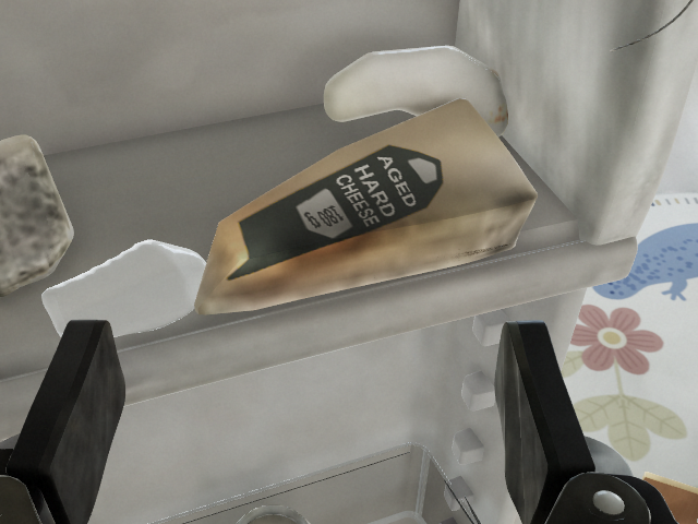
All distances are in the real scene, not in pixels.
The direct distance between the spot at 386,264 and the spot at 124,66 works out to 14.1 cm.
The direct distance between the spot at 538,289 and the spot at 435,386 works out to 25.8 cm.
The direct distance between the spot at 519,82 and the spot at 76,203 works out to 18.5 cm.
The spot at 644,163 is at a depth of 26.4 cm.
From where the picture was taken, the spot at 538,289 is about 28.8 cm away.
